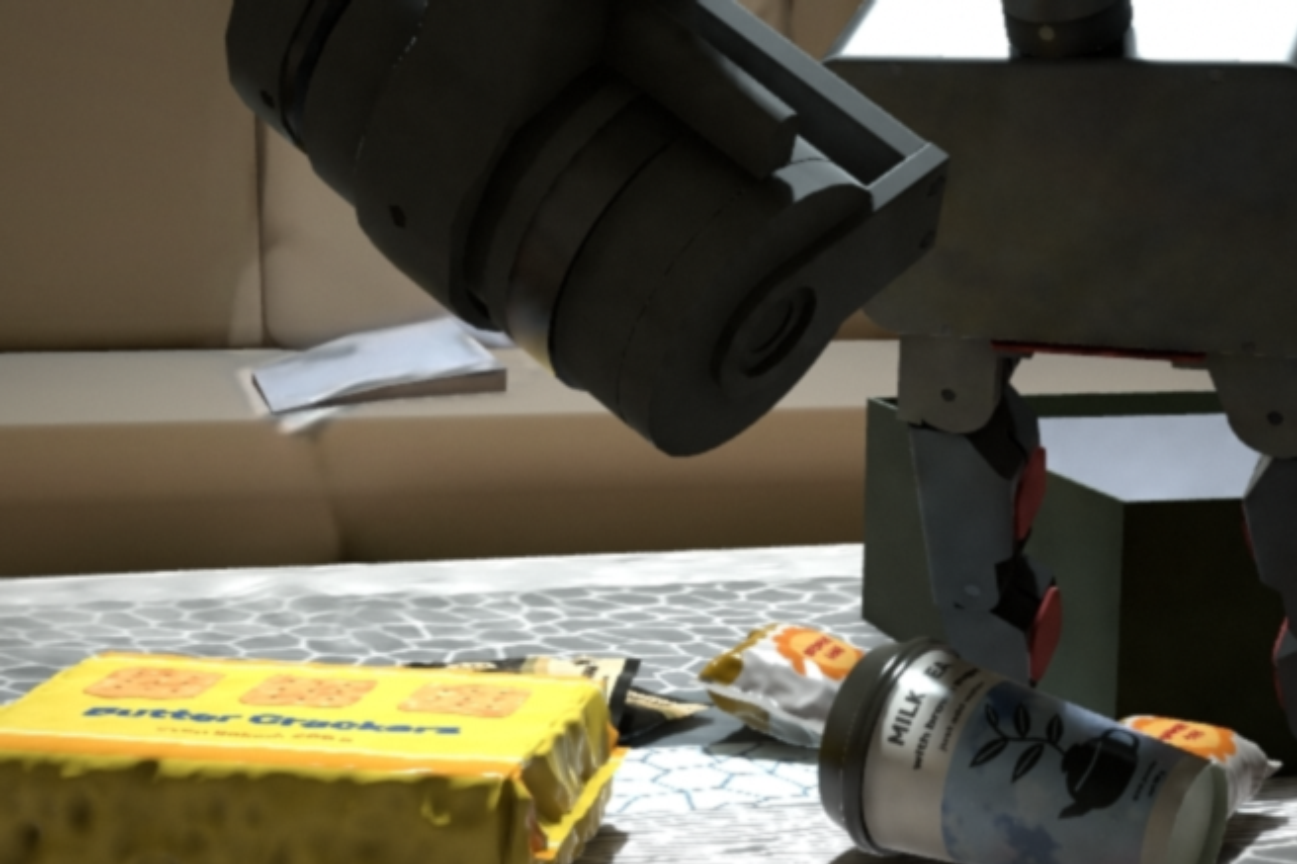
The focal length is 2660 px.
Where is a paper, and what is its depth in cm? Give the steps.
Location: (439, 348)
Endpoints: (251, 377), (490, 353)
Size in the image = sqrt((490 - 251)^2 + (377 - 353)^2) = 240 px
True size: about 20.5 cm
Depth = focal length * true size / size in the image = 2660 * 20.5 / 240 = 227.2 cm
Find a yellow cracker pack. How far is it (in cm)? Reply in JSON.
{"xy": [380, 791], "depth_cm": 89.2}
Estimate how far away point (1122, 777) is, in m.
0.930
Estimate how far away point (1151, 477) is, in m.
1.443
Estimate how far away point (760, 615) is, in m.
1.417
